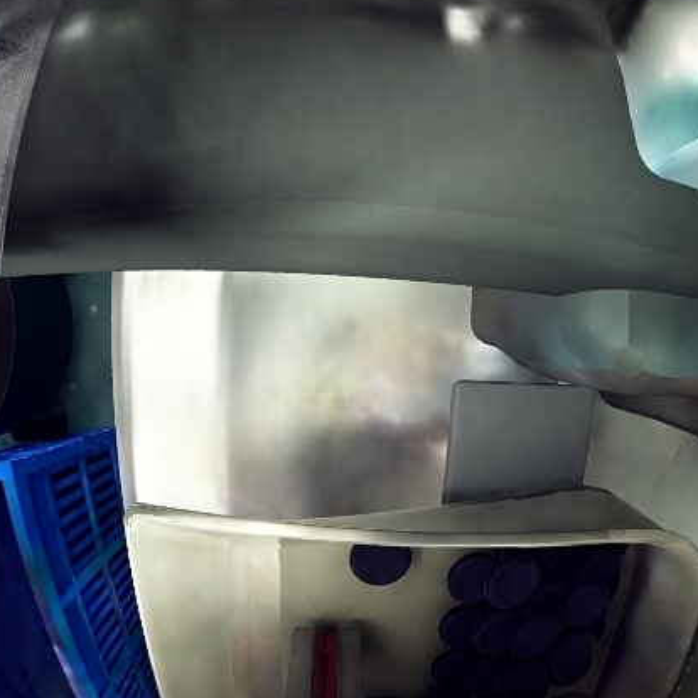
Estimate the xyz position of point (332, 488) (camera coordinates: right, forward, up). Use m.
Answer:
(-0.007, 0.182, -0.059)

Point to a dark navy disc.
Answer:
(481, 680)

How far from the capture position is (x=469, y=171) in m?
0.047

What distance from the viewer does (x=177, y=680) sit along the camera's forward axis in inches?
3.00

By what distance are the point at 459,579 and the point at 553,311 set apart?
67 mm

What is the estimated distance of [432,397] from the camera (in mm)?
184

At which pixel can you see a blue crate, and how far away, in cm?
(14, 634), 53.5 cm

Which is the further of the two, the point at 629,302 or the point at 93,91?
the point at 629,302

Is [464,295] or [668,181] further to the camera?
[464,295]

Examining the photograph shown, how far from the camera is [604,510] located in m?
0.084

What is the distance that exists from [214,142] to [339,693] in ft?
0.331

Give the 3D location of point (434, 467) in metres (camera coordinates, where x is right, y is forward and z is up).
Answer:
(0.037, 0.185, -0.051)

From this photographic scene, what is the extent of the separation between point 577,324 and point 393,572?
0.069m

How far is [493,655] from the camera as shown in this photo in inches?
3.74

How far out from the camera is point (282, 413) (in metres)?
0.179

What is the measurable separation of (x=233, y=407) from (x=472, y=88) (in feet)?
0.508

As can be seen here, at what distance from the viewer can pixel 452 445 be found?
102 millimetres

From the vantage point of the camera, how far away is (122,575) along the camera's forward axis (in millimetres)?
695
